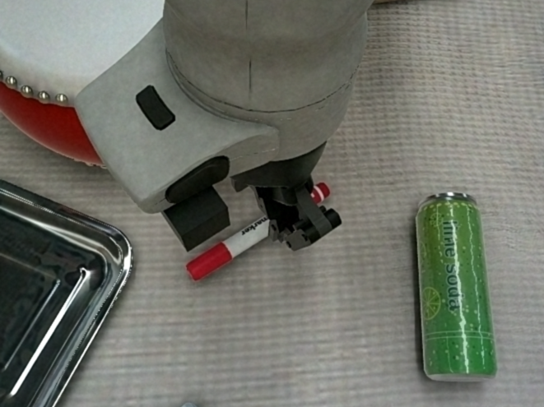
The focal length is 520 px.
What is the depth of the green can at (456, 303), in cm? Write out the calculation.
True span ~ 15.1 cm
Edges: (449, 192), (462, 381)
Span in the image = sqrt((462 - 449)**2 + (381 - 192)**2) = 189 px
Depth = focal length * true span / span in the image = 520 * 15.1 / 189 = 41.5 cm
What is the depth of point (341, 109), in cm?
24.5
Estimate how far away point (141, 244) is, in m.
0.454
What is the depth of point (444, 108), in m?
0.544
